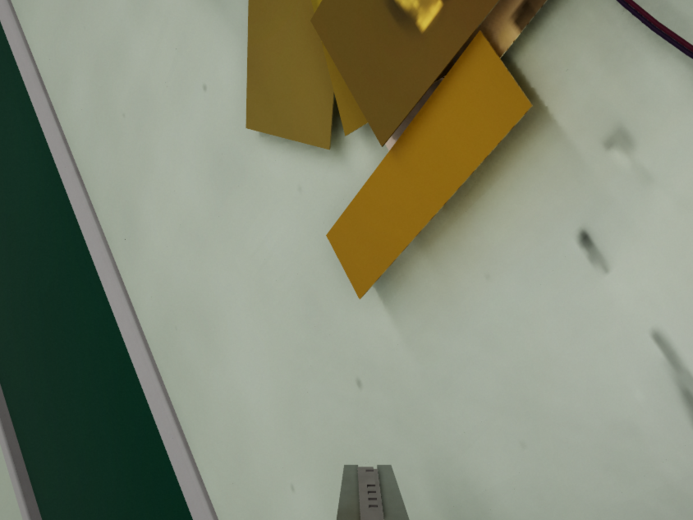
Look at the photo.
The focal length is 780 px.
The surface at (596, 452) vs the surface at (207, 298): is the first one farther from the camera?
no
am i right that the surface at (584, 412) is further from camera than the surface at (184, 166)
no
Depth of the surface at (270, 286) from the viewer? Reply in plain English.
The surface at (270, 286) sits about 31.0 centimetres away.
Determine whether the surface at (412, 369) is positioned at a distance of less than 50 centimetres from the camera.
yes
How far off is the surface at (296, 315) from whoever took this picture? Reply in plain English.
Approximately 29.8 centimetres.
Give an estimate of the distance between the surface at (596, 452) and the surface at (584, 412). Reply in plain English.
1.0 centimetres
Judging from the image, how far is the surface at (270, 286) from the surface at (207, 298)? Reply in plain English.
They're about 5.4 centimetres apart.
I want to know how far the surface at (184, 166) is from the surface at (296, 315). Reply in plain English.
Best guess: 10.1 centimetres.
